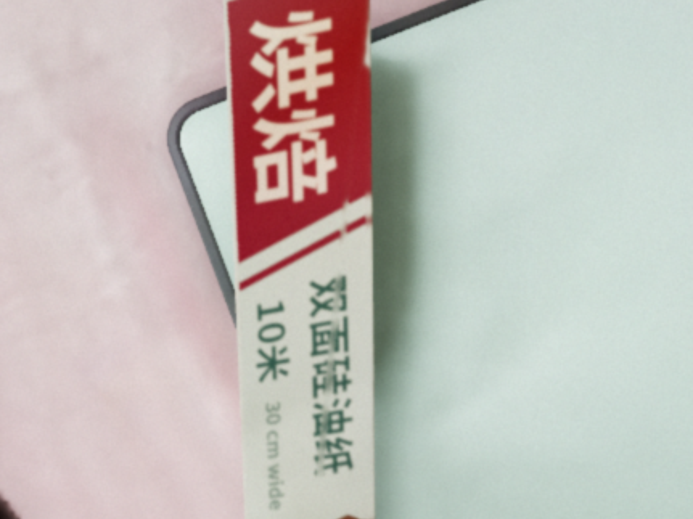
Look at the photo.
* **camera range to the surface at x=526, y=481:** 6.8 inches
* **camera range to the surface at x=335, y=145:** 4.9 inches
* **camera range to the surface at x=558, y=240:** 6.7 inches
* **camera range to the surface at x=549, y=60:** 6.6 inches
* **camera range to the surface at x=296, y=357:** 5.0 inches
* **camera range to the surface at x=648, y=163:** 6.7 inches
